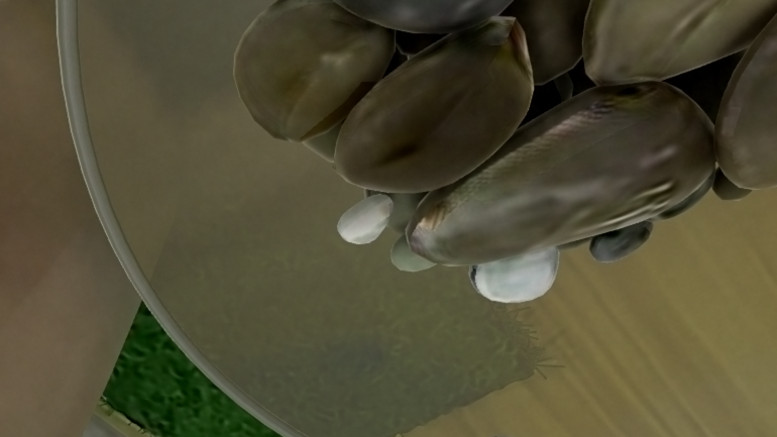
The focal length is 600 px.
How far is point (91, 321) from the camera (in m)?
0.168
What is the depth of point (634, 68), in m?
0.132
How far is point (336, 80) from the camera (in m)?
0.142
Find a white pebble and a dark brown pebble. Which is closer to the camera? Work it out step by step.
White pebble: at (371, 219), depth ≈ 17.7 cm
Dark brown pebble: at (486, 98), depth ≈ 12.4 cm
Depths: 12.4 < 17.7
Closer to the camera: dark brown pebble
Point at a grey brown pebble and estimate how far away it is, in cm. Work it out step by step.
Position in the image: (521, 203)
Edges: (539, 116), (578, 240)
Size in pixels = √((578 - 539)² + (240 - 116)²) = 130 px
Actual size ≈ 3.4 cm
Depth = focal length · actual size / size in pixels = 600 · 3.4 / 130 = 15.7 cm
